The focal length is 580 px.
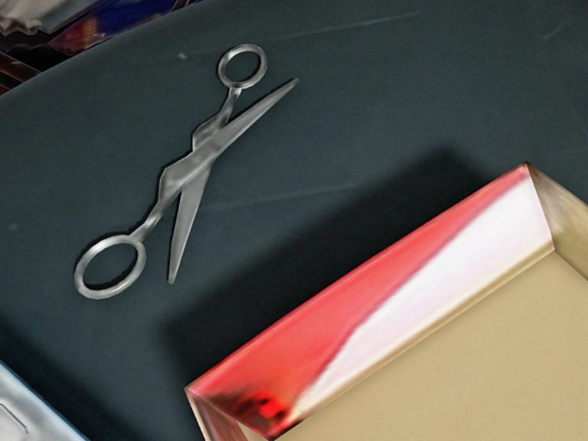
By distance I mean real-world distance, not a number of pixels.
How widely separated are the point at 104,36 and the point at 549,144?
74.6 cm

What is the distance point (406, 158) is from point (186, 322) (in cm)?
10.7

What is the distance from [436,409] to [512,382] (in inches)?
0.98

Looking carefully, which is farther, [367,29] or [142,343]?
[367,29]

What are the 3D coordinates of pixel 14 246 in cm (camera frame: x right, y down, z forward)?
(-11.2, 1.1, 23.1)

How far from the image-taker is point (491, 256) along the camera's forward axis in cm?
19.0

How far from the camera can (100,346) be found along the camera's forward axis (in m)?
0.201

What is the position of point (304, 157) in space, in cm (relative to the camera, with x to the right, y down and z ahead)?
(0.4, -2.6, 23.9)

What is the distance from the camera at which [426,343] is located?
185 mm

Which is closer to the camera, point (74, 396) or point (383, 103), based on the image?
point (74, 396)

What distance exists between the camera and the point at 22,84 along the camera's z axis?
29.1 cm

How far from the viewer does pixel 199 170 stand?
23.6 cm

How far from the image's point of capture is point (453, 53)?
26.3cm

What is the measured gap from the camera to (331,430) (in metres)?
0.173

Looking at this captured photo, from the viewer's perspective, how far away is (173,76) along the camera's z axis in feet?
0.916

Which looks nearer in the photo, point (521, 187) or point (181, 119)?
point (521, 187)

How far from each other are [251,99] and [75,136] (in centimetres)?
8.2

